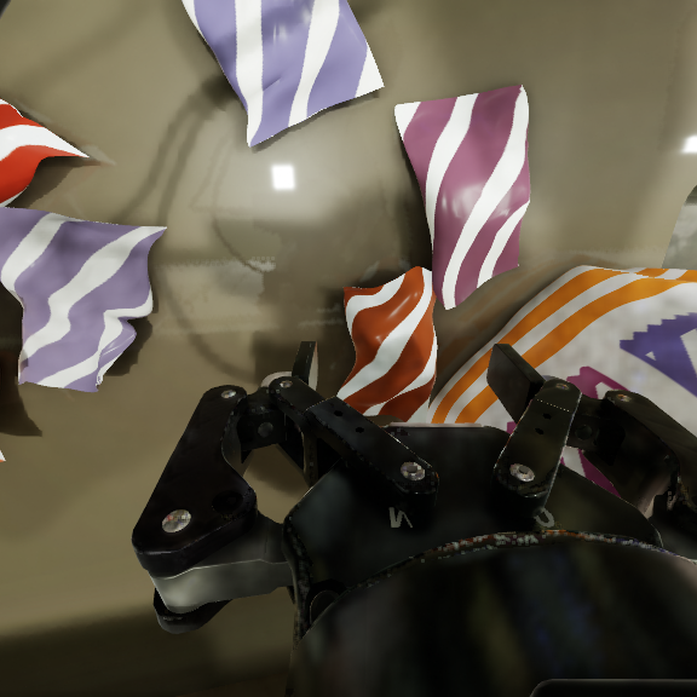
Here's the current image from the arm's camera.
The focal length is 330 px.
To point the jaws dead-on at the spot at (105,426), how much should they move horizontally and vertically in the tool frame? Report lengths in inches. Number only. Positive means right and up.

[-7.7, -2.8]

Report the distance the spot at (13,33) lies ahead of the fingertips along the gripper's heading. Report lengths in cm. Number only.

4.3

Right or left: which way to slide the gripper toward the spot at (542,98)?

right

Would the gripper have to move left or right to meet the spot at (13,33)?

left

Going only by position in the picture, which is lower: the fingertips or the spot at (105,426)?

The spot at (105,426)

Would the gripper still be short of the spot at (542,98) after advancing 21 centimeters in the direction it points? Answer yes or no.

No

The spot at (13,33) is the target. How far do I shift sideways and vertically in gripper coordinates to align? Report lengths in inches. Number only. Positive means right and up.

[-7.0, 5.6]

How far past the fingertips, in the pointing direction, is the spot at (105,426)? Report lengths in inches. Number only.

1.1

